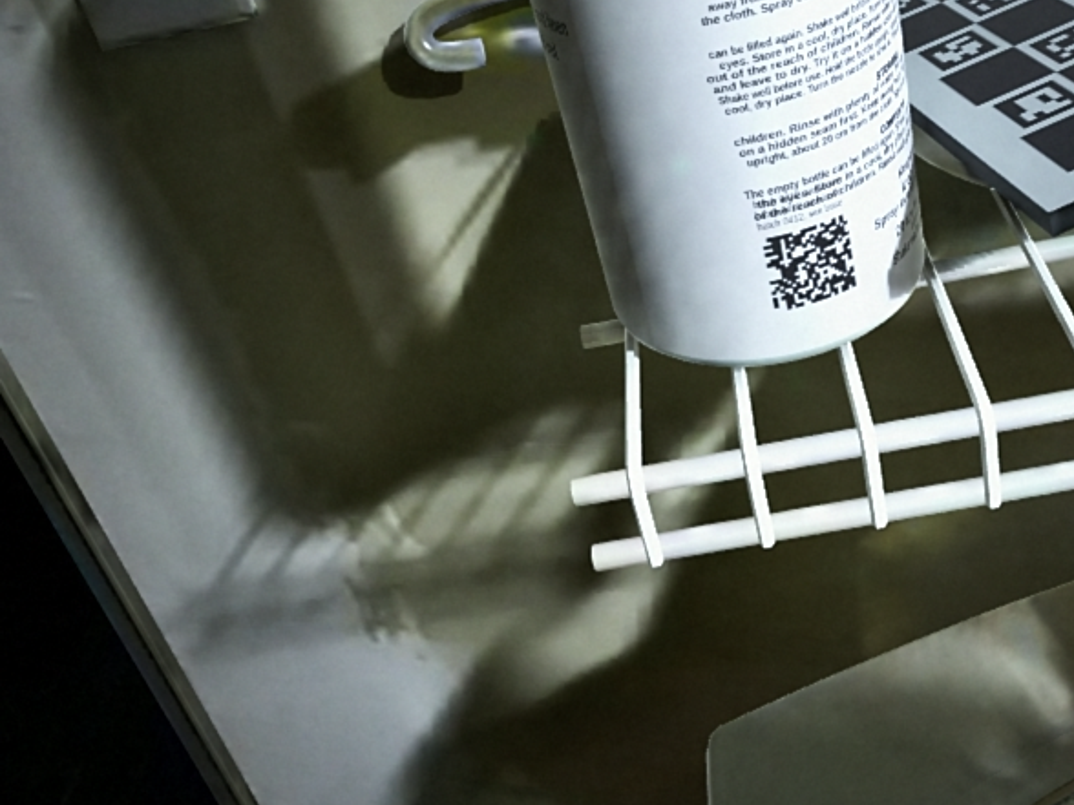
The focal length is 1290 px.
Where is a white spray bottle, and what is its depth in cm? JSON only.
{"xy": [769, 132], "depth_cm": 26.6}
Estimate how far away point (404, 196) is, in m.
0.598
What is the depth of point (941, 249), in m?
0.627
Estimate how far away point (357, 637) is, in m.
0.749
